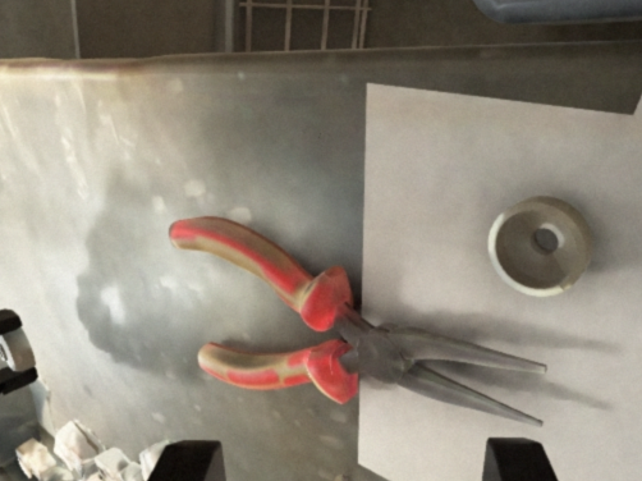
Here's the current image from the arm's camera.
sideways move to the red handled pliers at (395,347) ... 10 millimetres right
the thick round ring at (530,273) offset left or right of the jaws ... 44 millimetres right
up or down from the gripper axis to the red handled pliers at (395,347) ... down
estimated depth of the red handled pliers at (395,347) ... 166 millimetres
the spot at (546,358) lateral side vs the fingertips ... right
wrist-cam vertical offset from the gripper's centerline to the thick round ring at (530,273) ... 10 millimetres up
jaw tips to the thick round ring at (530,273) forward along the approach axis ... 60 millimetres
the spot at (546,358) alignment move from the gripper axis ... 53 millimetres right; 17 millimetres down
